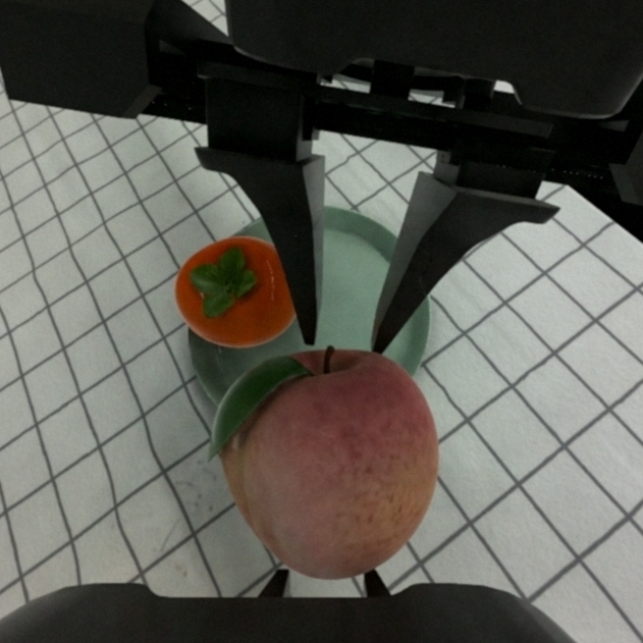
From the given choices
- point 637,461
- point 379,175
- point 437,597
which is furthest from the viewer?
point 379,175

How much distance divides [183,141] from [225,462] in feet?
1.151

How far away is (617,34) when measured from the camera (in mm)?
27

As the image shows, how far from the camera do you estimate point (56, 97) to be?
0.076m

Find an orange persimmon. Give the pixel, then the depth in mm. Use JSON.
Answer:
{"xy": [232, 286], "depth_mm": 223}

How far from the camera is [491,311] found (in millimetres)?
239

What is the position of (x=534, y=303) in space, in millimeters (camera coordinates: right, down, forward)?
(160, -14, 235)

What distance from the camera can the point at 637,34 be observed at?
1.06 inches

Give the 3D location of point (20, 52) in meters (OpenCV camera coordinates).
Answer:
(-0.065, -0.059, 0.073)

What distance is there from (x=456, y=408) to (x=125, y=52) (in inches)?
9.36

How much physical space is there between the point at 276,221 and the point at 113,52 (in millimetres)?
51

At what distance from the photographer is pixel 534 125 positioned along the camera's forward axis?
0.078 m

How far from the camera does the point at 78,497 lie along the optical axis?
0.258 m

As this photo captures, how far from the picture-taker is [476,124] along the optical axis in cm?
8.0

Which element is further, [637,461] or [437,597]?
[637,461]

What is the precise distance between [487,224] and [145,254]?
1.013 feet

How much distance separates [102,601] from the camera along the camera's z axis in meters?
0.024

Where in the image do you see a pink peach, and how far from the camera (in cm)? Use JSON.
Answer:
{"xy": [353, 491], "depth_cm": 8.7}

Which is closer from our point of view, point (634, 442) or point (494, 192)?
point (494, 192)
